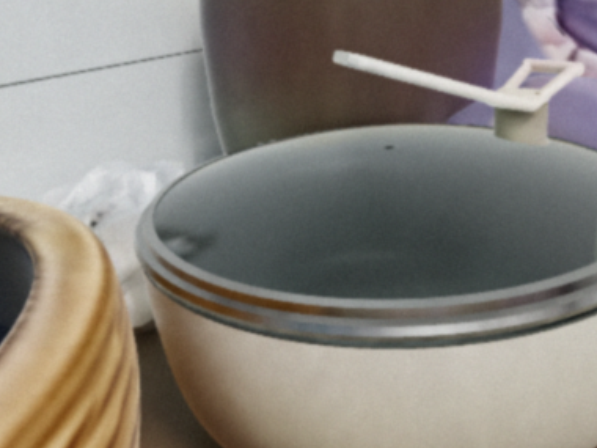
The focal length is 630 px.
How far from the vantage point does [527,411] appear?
0.812 ft

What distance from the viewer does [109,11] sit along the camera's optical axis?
59.7 cm

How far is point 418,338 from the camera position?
0.231 meters

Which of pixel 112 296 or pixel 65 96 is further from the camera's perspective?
pixel 65 96

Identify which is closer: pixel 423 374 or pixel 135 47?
pixel 423 374

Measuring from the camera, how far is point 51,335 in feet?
0.636

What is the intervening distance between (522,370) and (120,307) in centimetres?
15.4

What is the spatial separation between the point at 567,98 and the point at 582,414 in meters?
0.277

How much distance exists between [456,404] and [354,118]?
30.5 centimetres

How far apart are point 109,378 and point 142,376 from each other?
0.810 feet

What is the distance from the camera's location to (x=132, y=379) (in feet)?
0.750

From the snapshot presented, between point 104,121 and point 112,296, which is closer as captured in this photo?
point 112,296

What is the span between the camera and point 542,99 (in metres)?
0.358

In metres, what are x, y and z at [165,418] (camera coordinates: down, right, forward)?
(0.122, -0.083, 0.389)

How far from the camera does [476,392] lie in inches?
9.39

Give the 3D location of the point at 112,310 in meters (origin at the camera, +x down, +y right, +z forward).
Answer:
(0.030, -0.065, 0.220)

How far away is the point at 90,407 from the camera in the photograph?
0.602 ft

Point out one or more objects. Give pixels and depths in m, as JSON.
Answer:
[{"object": "cookware", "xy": [481, 209], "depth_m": 0.283}]
